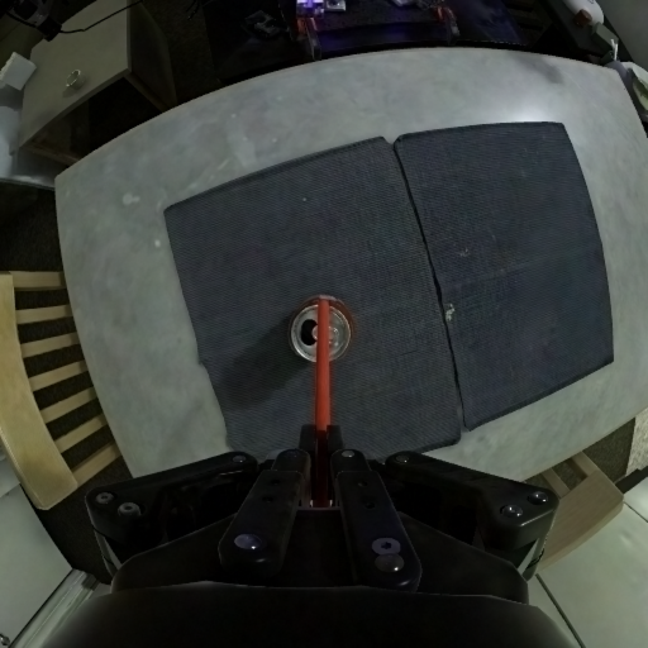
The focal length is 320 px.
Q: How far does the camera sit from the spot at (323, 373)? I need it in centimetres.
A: 18.4
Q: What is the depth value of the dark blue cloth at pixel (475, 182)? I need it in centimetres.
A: 38.7
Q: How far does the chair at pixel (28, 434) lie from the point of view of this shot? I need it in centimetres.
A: 36.5
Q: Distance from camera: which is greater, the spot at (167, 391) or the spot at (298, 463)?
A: spot at (167, 391)
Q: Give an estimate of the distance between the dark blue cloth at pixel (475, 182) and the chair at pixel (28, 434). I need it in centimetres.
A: 82.6
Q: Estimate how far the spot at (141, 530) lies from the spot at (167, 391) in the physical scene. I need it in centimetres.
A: 42.9
